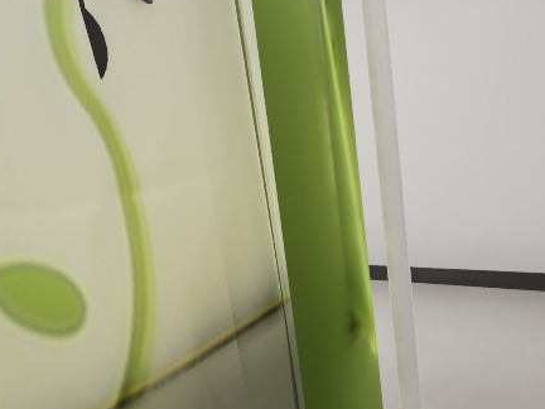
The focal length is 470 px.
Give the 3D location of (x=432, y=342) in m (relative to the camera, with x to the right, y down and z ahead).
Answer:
(0.645, 0.566, 1.949)

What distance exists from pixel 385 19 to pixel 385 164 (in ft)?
0.47

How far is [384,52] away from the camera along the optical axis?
49.3cm

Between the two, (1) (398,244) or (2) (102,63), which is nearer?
(2) (102,63)

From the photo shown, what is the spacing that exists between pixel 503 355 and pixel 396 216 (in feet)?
5.12

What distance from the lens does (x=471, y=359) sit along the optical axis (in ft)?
5.85

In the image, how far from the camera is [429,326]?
2109mm

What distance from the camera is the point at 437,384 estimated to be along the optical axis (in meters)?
1.63

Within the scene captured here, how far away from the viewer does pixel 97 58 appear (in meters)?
0.28

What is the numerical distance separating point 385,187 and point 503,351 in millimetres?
1605

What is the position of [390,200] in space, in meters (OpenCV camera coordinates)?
(0.124, -0.004, 0.513)

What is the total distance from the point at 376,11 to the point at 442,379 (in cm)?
150.4

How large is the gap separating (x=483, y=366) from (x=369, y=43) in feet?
5.17

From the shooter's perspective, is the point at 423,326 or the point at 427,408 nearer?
the point at 427,408

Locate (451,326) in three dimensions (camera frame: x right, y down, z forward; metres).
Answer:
(0.768, 0.532, 2.086)

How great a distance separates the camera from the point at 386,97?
0.50 m

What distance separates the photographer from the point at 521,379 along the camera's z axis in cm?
161.7

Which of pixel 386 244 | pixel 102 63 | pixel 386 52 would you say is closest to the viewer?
pixel 102 63

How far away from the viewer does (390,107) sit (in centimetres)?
50.0

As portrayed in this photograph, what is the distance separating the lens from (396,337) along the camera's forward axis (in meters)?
0.54

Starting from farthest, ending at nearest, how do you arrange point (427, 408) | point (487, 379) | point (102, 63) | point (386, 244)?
point (487, 379) → point (427, 408) → point (386, 244) → point (102, 63)
